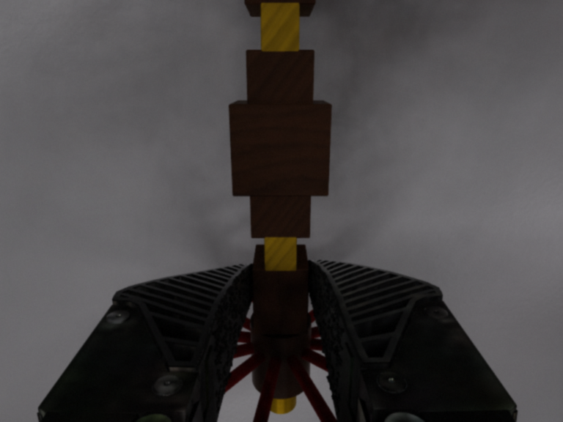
How far off is the spot at [391, 32] from whoever took this picture, in cm?
15.9 centimeters or so.
How far away from the viewer does the axle at [297, 143] sit, in cm?
The axle at [297, 143] sits about 10.8 centimeters away.
Is the spot at [497, 311] further back in the scene than the spot at [561, 88]? Answer yes or no.
Yes
How far does the camera sit from the spot at [192, 190], in cm?
Its depth is about 17.3 centimeters.
